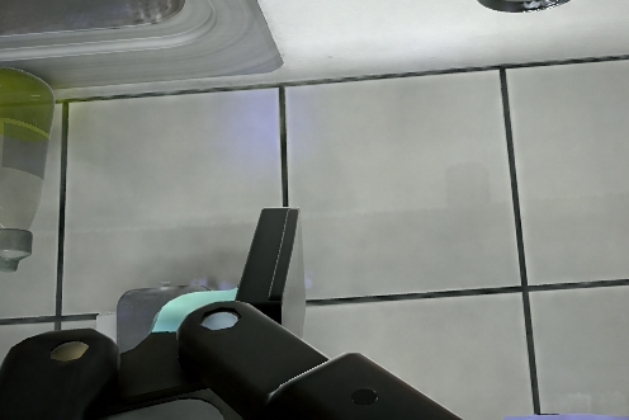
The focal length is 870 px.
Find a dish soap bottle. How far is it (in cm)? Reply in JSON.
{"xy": [20, 152], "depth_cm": 70.2}
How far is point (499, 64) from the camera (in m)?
0.782
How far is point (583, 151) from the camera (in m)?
0.759
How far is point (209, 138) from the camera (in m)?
0.786
